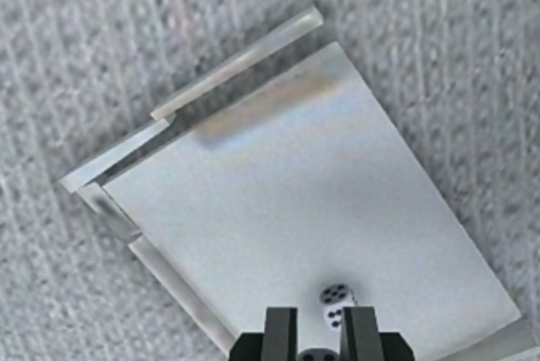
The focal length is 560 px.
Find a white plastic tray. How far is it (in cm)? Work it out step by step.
Location: (244, 225)
Edges: (200, 328), (427, 175)
Size in the image = √((427 - 200)² + (328 - 175)²) = 274 px
Actual size ≈ 9.8 cm
Distance = focal length × actual size / size in the image = 560 × 9.8 / 274 = 20.0 cm
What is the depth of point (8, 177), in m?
0.194
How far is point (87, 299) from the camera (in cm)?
21.2
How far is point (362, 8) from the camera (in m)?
0.172
